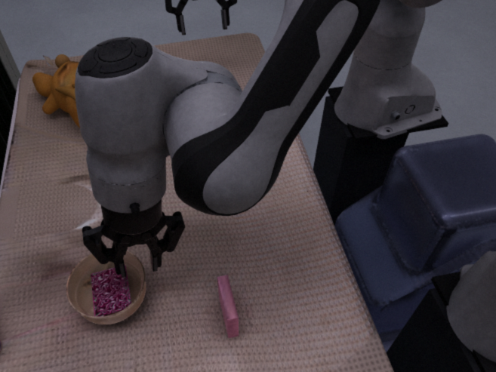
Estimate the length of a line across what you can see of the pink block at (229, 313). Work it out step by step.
Real size ≈ 9.2 cm
Opposite edges: (221, 276), (235, 336)
Size in pixels = √((235 − 221)² + (336 − 276)²) = 62 px
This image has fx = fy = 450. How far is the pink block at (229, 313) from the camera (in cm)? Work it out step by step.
Depth = focal length × real size ÷ size in pixels = 450 × 9.2 ÷ 62 = 66.8 cm
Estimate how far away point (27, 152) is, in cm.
93.9
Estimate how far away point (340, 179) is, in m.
1.03
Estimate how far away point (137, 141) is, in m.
0.44
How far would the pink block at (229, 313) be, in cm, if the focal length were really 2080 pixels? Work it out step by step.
Depth = focal length × real size ÷ size in pixels = 2080 × 9.2 ÷ 62 = 308.6 cm
